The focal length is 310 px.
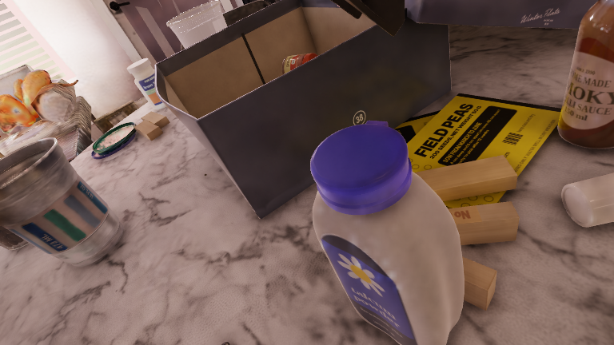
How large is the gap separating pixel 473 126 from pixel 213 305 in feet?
0.955

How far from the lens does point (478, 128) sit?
30.2 centimetres

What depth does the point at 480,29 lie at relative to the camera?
1.546ft

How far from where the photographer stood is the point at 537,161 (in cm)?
25.8

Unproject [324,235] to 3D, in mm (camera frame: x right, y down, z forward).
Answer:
(9, 30, 149)

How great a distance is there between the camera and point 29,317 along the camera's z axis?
0.315 meters

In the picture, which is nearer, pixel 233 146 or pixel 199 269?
pixel 233 146

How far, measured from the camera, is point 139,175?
47.2 centimetres

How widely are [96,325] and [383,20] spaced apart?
34.6cm

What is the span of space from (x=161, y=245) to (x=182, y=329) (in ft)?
0.371

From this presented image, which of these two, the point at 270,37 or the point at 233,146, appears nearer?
the point at 233,146

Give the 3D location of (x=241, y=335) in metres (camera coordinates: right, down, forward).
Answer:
(-0.048, 0.120, 0.227)

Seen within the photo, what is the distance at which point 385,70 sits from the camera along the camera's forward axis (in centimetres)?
30.4

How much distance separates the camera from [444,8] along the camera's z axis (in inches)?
10.51

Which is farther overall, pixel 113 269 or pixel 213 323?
pixel 113 269

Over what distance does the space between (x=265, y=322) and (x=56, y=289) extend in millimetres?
262

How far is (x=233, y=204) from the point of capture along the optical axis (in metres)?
0.346
